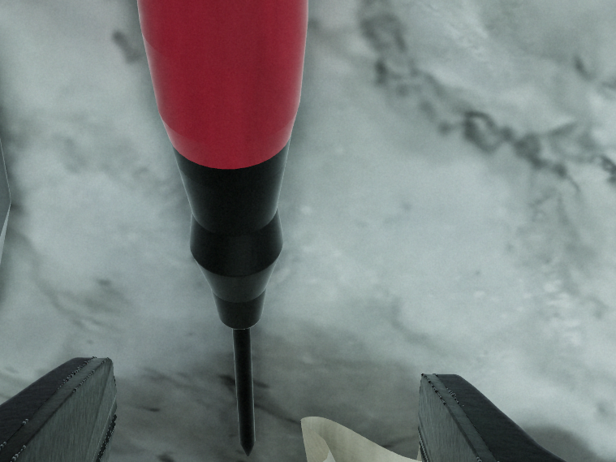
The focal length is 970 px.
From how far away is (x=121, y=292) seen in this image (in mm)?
213

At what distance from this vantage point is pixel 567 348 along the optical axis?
0.227 meters

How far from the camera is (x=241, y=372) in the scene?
218mm

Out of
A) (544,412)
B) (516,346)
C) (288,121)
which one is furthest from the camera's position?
(544,412)

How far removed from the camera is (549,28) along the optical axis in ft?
0.534

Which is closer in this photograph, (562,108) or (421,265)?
(562,108)

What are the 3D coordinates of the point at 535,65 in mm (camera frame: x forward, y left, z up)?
(168, -39, 29)

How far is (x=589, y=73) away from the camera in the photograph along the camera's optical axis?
0.170 metres

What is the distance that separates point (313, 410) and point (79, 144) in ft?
0.330

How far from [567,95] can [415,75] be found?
28 millimetres

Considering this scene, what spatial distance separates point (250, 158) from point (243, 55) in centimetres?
2.2

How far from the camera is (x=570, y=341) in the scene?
0.739 ft

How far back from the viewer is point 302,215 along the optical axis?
0.195 meters

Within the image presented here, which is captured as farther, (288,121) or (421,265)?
(421,265)

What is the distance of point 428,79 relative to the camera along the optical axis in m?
0.171

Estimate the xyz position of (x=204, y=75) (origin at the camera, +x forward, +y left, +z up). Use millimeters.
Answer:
(142, 15, 23)

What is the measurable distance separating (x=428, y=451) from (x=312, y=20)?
7.2cm

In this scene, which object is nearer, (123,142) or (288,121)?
(288,121)

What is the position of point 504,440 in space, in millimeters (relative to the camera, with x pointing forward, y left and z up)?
(112, -23, -24)

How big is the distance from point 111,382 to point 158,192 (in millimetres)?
52

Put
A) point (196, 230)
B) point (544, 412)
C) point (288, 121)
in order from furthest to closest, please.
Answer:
1. point (544, 412)
2. point (196, 230)
3. point (288, 121)

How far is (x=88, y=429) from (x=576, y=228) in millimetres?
110

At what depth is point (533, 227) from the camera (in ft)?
0.649
